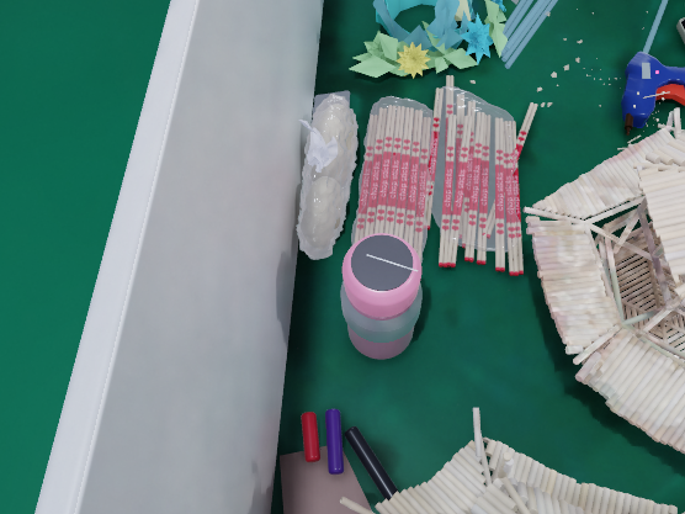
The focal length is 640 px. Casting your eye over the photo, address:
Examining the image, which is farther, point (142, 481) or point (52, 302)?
point (52, 302)

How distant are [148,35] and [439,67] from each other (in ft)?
1.256

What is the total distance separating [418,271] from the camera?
50.4 centimetres

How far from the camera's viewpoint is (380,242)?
0.511 meters

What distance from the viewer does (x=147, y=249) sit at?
0.819 ft

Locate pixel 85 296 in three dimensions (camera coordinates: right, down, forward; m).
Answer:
(-0.266, 0.041, 0.666)

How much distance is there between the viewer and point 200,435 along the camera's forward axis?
0.333 m

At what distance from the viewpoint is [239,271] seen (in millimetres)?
409

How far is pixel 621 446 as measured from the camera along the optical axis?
573 mm

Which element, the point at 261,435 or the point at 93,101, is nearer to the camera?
the point at 261,435

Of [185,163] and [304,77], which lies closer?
[185,163]

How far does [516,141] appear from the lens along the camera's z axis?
2.384 feet

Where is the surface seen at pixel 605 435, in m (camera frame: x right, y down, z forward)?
(0.238, 0.161, 0.578)

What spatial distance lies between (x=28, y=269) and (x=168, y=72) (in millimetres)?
487

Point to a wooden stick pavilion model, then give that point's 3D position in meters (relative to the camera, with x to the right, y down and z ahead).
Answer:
(652,388), at (0.232, 0.099, 0.479)

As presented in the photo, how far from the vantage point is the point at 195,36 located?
30.0cm

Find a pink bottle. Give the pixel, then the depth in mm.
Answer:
(377, 274), 497 mm

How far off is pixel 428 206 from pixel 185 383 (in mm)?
436

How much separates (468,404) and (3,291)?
48.9 cm
